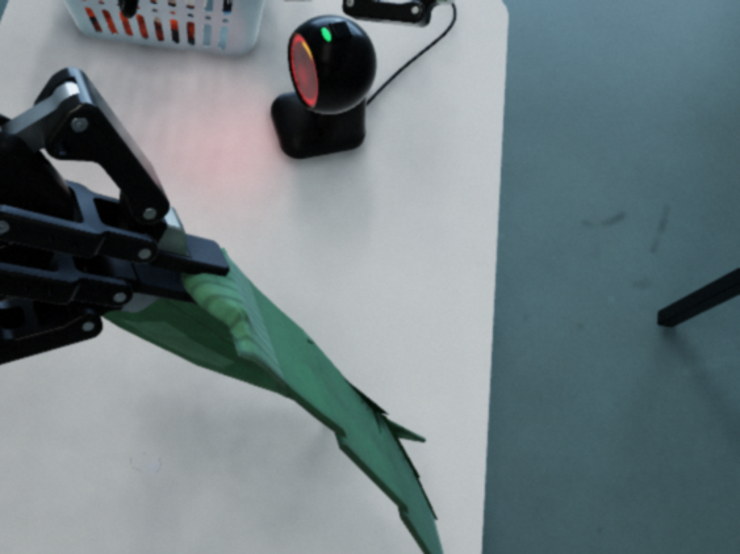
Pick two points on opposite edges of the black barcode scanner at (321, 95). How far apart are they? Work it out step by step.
Real size ≈ 15.5 cm
Edges: (312, 157), (335, 14)
Size in pixels = √((335 − 312)² + (157 − 14)²) = 145 px
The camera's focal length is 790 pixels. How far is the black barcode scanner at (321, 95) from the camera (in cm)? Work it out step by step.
Distance from the camera = focal length × real size ÷ size in pixels = 790 × 15.5 ÷ 145 = 84.4 cm
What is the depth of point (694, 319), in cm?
171.0
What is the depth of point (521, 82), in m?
1.93
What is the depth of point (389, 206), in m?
0.87
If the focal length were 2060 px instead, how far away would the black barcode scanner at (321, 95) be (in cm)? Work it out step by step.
Distance from the camera = focal length × real size ÷ size in pixels = 2060 × 15.5 ÷ 145 = 220.2 cm
